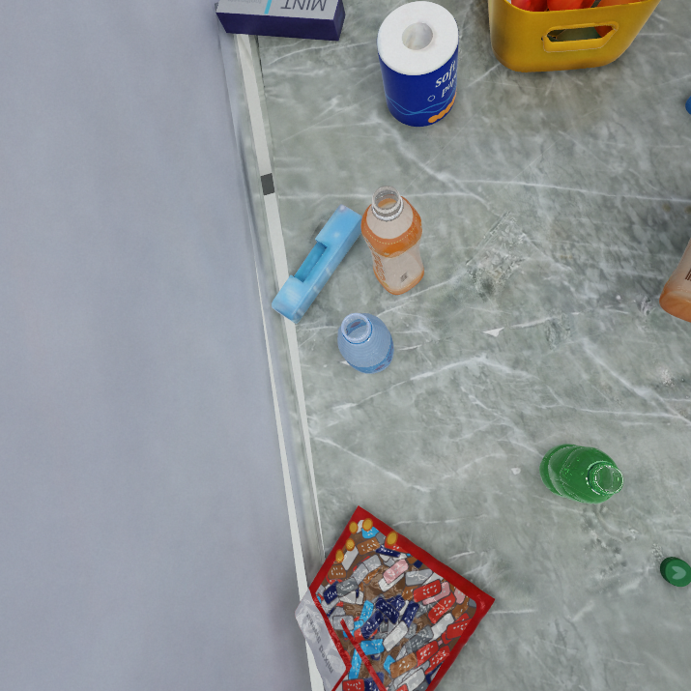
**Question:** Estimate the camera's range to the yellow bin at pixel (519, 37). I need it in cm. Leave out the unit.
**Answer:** 63.8

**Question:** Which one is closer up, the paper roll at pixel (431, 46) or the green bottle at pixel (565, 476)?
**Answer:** green bottle

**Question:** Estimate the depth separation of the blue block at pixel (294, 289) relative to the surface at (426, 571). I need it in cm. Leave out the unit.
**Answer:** 8.8

